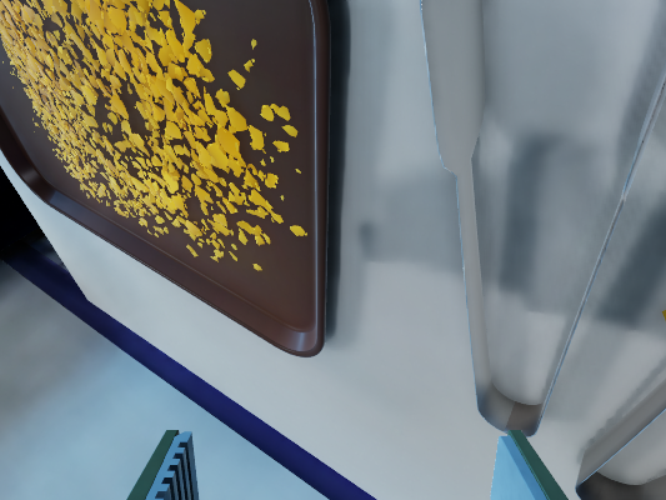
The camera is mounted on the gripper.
From the viewpoint of this photo, point column 586, row 256 is 17.9 centimetres away.
Of point column 357, row 378 and point column 94, row 88, the one sitting further away is point column 357, row 378.
Point column 265, row 336 and point column 541, row 244 differ in depth, and the closer of them is point column 541, row 244.
The z-distance from the camera to point column 341, row 44 is 18.3 centimetres.
Point column 472, row 284 appears at a camera distance of 19.8 centimetres.
Taking depth into account, point column 586, row 256 and point column 541, row 244 are 1.7 centimetres apart.
